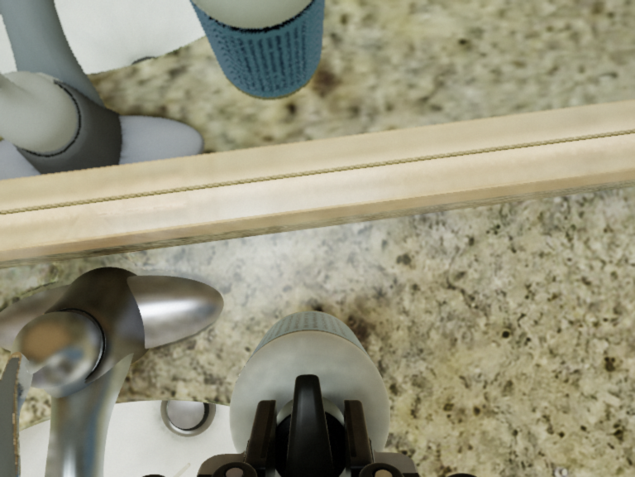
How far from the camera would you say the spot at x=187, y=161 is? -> About 6.3 inches
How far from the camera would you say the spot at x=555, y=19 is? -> About 3.5 inches
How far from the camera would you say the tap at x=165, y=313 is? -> About 13.0 inches
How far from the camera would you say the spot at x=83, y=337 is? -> About 10.5 inches
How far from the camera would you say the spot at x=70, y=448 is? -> About 10.7 inches
